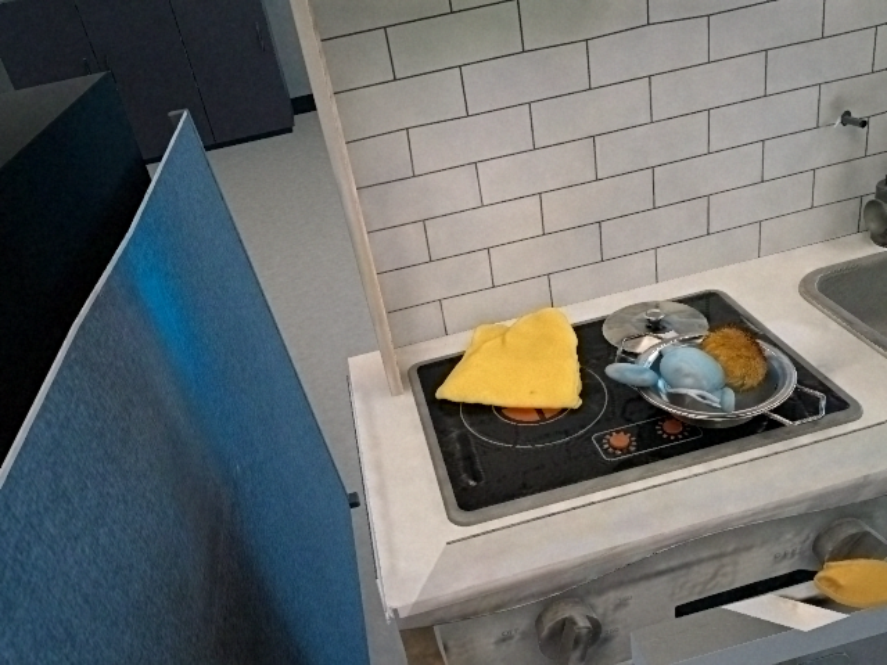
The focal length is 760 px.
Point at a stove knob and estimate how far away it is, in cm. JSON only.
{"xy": [566, 628], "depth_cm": 45.0}
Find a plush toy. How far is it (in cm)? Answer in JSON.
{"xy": [742, 366], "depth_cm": 47.6}
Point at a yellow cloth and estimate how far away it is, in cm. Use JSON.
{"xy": [498, 358], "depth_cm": 58.5}
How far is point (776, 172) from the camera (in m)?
0.659
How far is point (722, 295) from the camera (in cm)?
64.2
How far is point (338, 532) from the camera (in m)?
1.276
